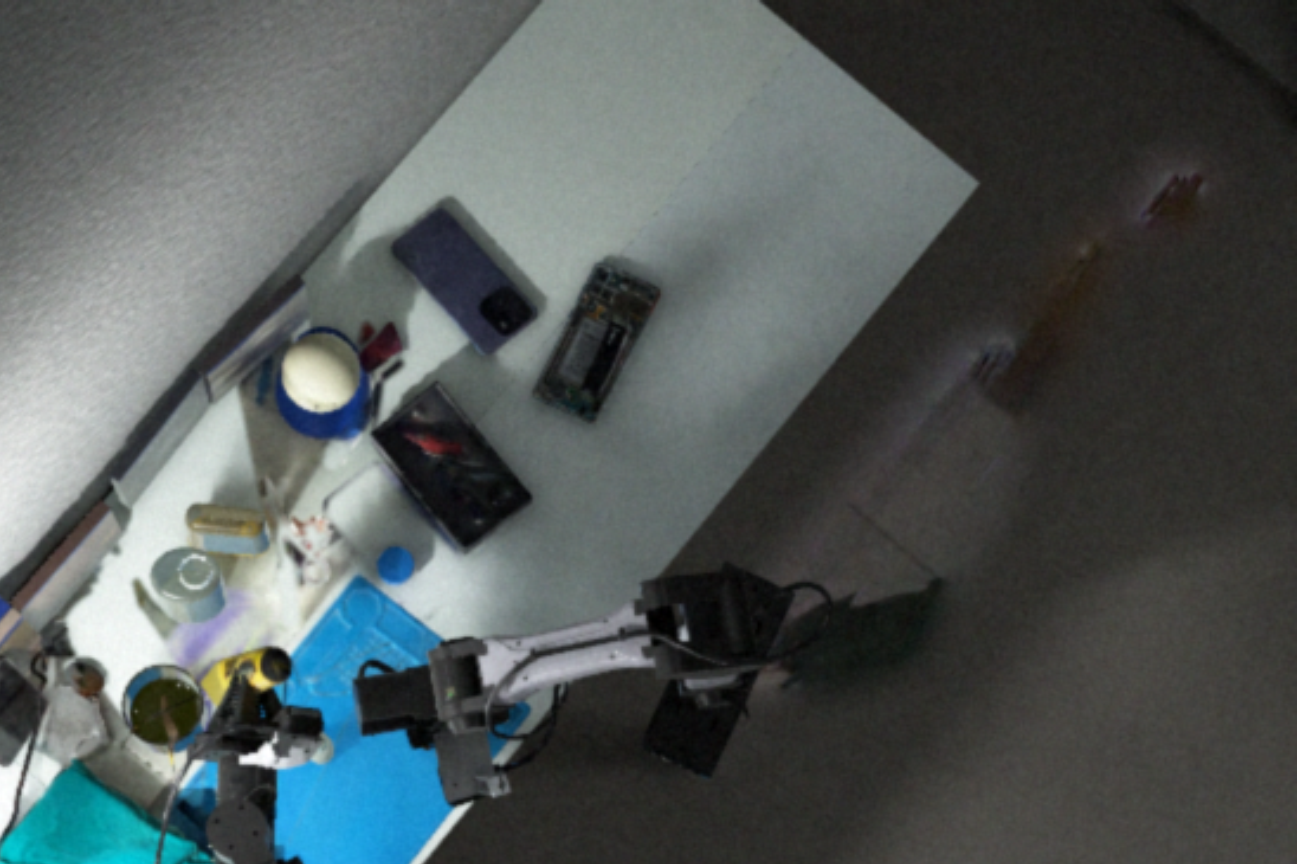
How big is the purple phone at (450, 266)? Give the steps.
Actual size ≈ 15.6 cm
Endpoints: (412, 225), (514, 336)
Size in the image = √((514 − 412)² + (336 − 225)²) = 151 px
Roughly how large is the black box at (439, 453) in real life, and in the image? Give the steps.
Actual size ≈ 16.2 cm
Endpoints: (402, 407), (499, 527)
Size in the image = √((499 − 402)² + (527 − 407)²) = 154 px
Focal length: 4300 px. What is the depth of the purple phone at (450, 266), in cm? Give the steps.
Depth = focal length × actual size ÷ size in the image = 4300 × 15.6 ÷ 151 = 444.2 cm
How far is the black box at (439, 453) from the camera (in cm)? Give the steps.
Depth = focal length × actual size ÷ size in the image = 4300 × 16.2 ÷ 154 = 452.3 cm
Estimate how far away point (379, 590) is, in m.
4.382
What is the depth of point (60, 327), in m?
3.644
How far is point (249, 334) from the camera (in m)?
4.247
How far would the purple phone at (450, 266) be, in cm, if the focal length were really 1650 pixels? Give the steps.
Depth = focal length × actual size ÷ size in the image = 1650 × 15.6 ÷ 151 = 170.5 cm
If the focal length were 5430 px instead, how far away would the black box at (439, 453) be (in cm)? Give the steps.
Depth = focal length × actual size ÷ size in the image = 5430 × 16.2 ÷ 154 = 571.2 cm
